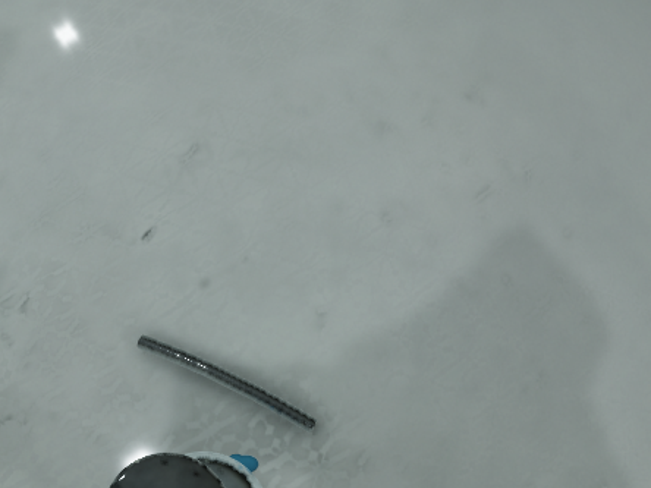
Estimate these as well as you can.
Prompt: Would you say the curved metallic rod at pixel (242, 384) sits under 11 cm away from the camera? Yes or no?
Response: no

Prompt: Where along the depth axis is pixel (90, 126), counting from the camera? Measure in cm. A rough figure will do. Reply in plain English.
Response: That's 29 cm.

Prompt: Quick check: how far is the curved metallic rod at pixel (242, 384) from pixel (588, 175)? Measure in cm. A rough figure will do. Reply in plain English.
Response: My estimate is 24 cm.

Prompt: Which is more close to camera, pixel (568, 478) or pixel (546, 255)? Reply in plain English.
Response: I'd say pixel (568, 478).

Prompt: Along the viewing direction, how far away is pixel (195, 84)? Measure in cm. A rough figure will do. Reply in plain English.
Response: It's roughly 31 cm from the lens.

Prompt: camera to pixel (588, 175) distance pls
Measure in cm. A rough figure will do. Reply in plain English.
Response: Approximately 31 cm.

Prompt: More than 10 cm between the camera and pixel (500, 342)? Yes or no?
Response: yes

